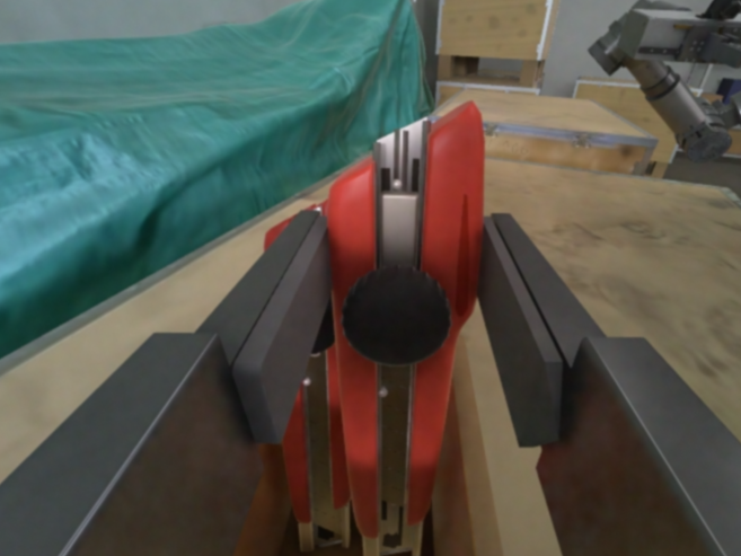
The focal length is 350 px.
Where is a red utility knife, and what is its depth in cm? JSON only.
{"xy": [400, 290], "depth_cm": 6.4}
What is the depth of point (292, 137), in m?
0.60
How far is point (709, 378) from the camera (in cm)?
25.0
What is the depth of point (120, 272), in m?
0.41
